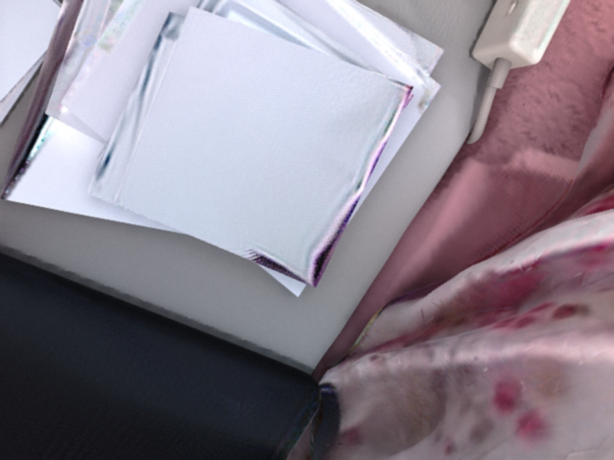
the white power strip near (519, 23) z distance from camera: 230mm
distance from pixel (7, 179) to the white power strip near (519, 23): 305mm
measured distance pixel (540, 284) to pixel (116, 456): 260mm
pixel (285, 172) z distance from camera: 247mm
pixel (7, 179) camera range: 245mm
